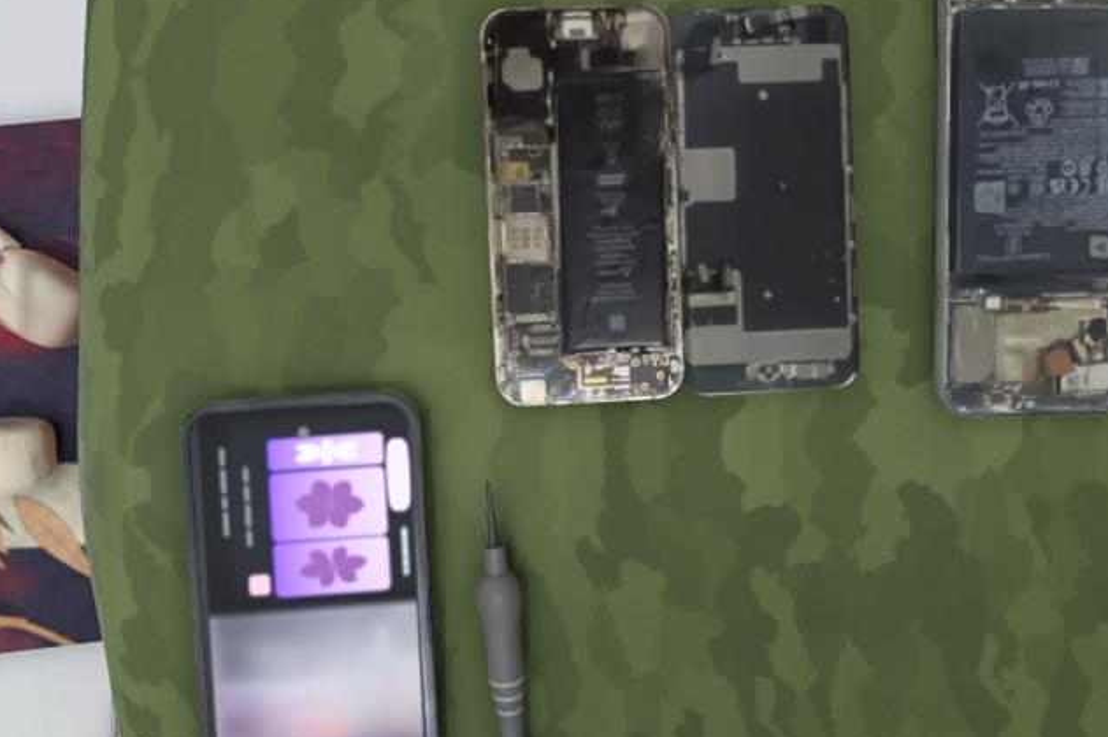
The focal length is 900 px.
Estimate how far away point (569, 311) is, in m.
0.316
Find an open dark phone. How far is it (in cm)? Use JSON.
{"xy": [1015, 95], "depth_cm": 31.7}
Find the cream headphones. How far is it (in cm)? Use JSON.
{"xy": [27, 293], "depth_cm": 54.5}
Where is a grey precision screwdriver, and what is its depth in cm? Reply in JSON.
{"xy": [508, 681], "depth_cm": 31.2}
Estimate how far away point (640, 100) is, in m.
0.314
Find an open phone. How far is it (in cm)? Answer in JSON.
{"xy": [611, 230], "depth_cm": 31.5}
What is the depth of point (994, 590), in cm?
33.5
